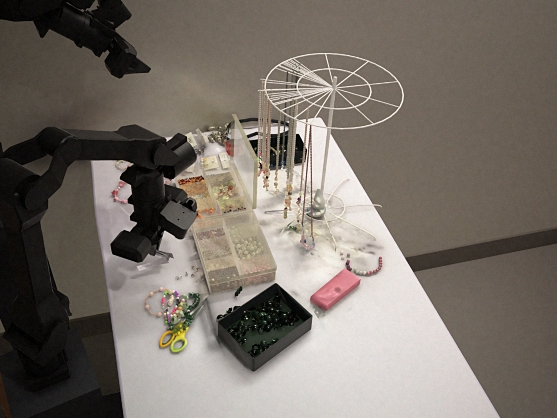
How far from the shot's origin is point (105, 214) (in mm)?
1347

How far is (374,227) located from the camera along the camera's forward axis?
1.351 m

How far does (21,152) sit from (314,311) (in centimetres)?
59.4

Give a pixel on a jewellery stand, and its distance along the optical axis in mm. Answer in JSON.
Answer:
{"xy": [318, 205], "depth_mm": 1348}

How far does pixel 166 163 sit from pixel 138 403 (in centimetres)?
39.9

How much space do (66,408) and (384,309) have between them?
0.592m

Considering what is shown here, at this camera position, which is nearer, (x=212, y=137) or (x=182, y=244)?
(x=182, y=244)

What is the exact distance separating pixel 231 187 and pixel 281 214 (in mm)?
134

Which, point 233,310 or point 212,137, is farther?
point 212,137

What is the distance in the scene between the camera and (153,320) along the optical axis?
3.764ft

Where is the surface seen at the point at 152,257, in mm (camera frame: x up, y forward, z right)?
(-99, 1260, -254)

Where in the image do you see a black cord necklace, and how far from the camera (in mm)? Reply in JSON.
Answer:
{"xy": [224, 139], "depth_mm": 1543}

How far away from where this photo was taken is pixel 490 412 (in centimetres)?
103.8

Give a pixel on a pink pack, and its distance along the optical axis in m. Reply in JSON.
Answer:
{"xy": [339, 287], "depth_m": 1.198}

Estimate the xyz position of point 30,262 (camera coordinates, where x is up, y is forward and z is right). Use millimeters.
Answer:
(-77, 888, -354)

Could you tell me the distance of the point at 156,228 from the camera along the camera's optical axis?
1107 mm

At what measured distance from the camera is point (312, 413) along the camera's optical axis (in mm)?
1023

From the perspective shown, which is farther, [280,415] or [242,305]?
[242,305]

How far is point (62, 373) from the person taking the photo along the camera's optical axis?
103.4cm

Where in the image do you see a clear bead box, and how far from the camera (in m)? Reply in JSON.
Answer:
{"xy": [221, 255], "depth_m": 1.218}

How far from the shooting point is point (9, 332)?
99.4 cm
